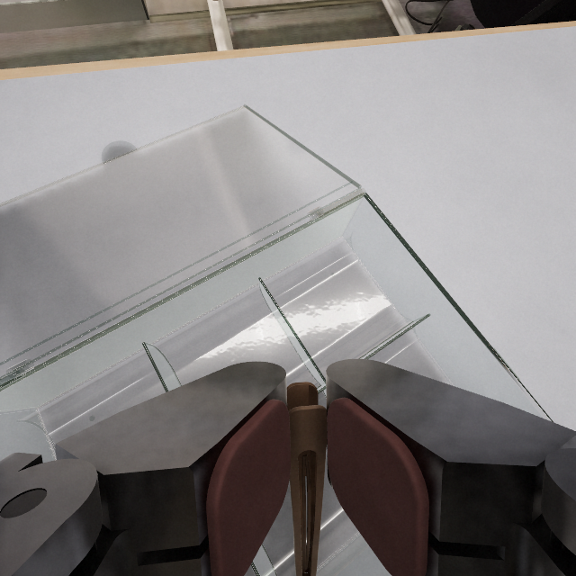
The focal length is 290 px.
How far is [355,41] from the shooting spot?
0.275m

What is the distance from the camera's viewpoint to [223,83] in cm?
20.9

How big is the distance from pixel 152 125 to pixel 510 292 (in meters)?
0.246

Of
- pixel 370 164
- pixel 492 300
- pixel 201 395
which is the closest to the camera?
pixel 201 395

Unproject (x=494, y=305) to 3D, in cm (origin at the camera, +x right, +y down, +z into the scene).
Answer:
(11.9, 1.0, 16.9)

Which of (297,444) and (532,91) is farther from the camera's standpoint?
(532,91)

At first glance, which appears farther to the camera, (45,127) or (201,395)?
(45,127)

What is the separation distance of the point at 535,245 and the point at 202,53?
0.300 m

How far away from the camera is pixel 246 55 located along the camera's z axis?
10.22 inches

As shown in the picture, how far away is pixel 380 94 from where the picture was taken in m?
0.216

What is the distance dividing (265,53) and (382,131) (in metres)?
0.144

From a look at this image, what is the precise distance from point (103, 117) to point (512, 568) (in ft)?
0.872

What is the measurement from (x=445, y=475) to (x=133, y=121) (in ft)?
0.782

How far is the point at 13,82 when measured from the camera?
0.196 meters

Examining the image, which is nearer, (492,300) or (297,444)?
(297,444)

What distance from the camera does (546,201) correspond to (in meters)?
0.196

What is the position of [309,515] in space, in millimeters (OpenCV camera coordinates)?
(7, 78, 101)

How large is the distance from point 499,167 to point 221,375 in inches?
9.01

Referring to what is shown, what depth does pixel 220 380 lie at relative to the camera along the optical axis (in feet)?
0.268

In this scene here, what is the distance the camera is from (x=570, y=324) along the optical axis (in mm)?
169

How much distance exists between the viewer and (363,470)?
0.215 feet

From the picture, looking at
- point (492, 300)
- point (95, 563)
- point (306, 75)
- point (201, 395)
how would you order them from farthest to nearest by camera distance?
point (306, 75) > point (492, 300) > point (201, 395) > point (95, 563)

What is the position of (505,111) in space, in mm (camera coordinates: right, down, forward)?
(163, -132, 219)
